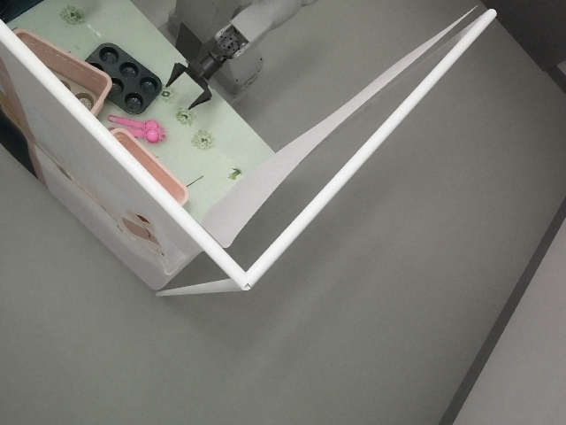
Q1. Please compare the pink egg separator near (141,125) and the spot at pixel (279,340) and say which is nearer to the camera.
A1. the pink egg separator near (141,125)

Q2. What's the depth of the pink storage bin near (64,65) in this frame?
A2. 1.48 m

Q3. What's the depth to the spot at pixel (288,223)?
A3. 2.55 m

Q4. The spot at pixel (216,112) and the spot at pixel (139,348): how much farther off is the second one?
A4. 0.45 m

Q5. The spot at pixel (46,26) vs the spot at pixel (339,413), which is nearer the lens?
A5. the spot at pixel (46,26)

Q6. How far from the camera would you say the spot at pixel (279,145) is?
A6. 2.61 m

